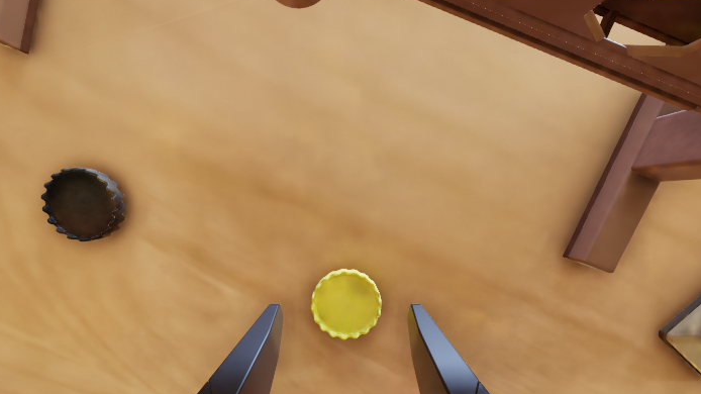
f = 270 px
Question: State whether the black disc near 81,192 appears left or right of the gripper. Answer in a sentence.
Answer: For the black disc near 81,192, it's left.

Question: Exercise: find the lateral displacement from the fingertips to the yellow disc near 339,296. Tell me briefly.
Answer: Looks like 0.003 metres to the left.

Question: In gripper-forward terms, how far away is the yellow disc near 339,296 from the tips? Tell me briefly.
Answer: About 0.011 metres.

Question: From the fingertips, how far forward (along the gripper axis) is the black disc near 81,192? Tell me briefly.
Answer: Looks like 0.036 metres.

